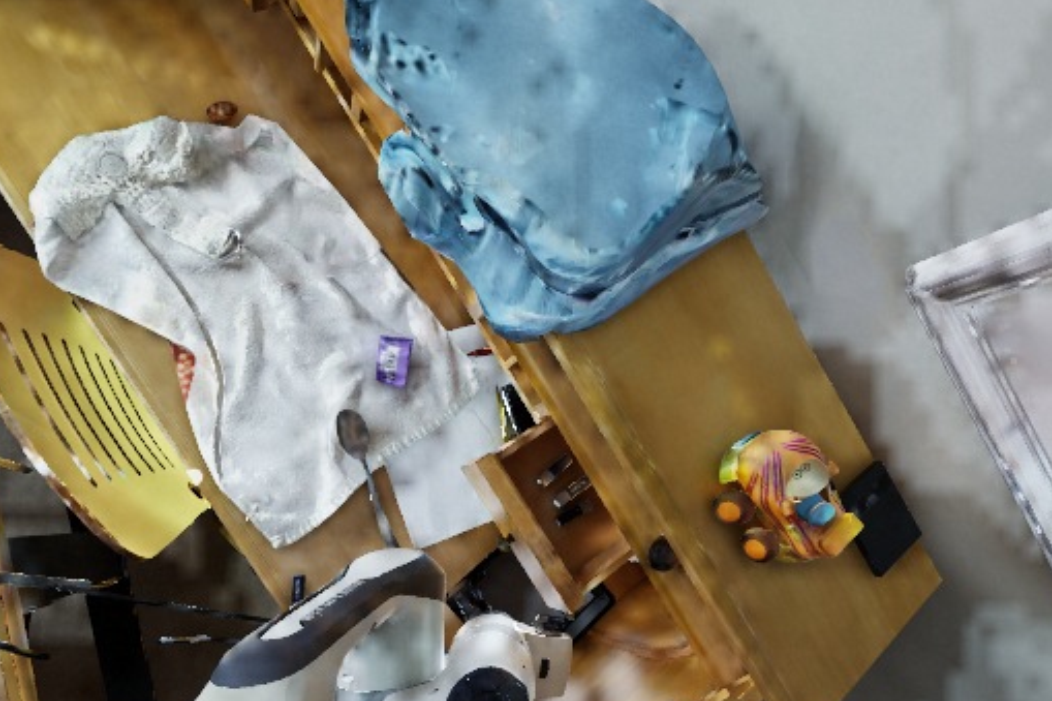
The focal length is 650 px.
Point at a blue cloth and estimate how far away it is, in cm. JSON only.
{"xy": [528, 67], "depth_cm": 50.2}
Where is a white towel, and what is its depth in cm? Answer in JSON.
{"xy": [215, 261], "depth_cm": 84.1}
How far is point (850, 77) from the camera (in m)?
0.55
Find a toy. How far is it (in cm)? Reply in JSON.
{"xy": [790, 476], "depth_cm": 57.0}
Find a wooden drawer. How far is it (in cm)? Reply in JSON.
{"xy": [530, 503], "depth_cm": 79.6}
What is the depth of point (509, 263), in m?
0.53
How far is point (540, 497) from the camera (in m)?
0.80
